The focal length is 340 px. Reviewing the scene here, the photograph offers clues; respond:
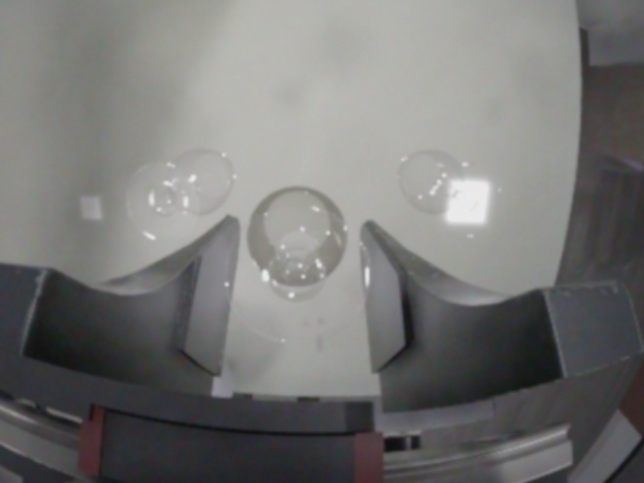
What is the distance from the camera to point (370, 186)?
32.7cm

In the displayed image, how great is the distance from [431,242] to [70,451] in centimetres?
35.2

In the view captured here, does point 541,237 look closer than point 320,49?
No

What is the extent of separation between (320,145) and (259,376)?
0.286 m

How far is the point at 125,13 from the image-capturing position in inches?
10.07

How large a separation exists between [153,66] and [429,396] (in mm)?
351

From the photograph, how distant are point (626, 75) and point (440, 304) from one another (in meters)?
1.357

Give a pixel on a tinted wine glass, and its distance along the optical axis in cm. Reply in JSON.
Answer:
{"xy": [315, 293], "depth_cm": 13.3}

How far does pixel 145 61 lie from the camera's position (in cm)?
27.6

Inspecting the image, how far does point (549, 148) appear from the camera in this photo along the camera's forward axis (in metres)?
0.316

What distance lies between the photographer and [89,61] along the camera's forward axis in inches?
10.64

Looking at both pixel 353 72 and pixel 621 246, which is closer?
pixel 353 72

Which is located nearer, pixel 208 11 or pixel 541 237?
pixel 208 11

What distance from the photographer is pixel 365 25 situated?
10.80 inches

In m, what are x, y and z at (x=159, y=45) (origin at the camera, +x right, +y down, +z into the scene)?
(-0.160, -0.193, 0.272)

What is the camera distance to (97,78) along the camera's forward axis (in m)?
0.278

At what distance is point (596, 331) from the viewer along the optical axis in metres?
0.034

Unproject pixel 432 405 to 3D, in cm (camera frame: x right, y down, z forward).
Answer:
(2.6, 3.9, 7.1)
